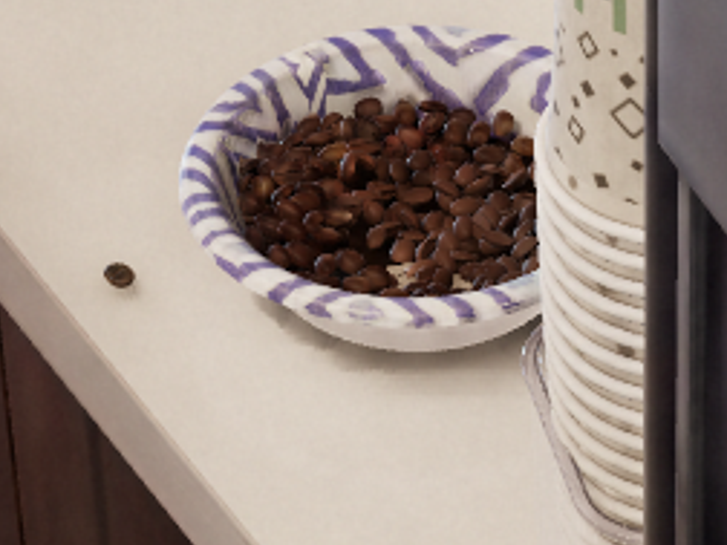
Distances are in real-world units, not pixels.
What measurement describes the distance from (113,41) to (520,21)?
14.1 cm

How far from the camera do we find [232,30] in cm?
170.4

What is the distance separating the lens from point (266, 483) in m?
1.528

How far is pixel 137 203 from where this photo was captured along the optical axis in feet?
5.361

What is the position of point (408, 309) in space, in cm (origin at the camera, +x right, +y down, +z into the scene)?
(1.4, 1.2, 152.8)

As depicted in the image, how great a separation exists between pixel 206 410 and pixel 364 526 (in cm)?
7.4

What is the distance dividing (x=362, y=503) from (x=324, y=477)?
17 mm

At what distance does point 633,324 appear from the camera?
1344 mm

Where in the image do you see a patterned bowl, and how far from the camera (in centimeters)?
(258, 162), 160.6 centimeters

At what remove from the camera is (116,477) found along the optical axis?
166.8 centimetres

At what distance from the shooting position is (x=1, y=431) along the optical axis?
177.6 centimetres

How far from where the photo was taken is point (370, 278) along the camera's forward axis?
1581mm

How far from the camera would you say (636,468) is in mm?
1375

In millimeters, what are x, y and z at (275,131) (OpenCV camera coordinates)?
(-29, -47, 1621)
